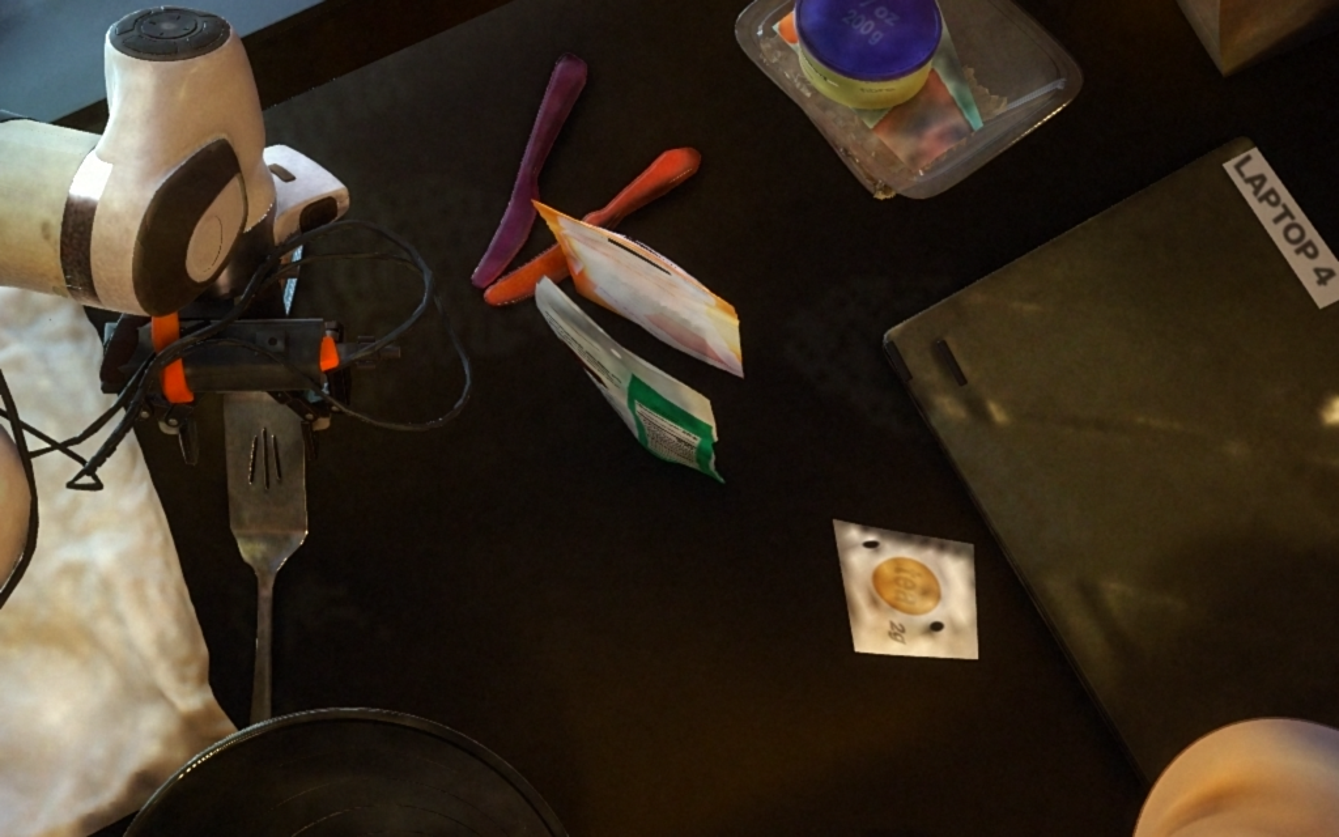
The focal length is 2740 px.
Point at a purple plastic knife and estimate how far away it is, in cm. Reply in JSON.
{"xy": [522, 204], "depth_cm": 188.1}
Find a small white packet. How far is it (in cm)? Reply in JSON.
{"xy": [891, 570], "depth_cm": 181.3}
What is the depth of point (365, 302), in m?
1.87
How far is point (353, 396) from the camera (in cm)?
185.7
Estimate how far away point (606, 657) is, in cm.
180.9
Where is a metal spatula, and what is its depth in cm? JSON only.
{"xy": [258, 512], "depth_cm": 183.0}
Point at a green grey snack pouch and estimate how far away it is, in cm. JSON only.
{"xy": [675, 407], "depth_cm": 166.9}
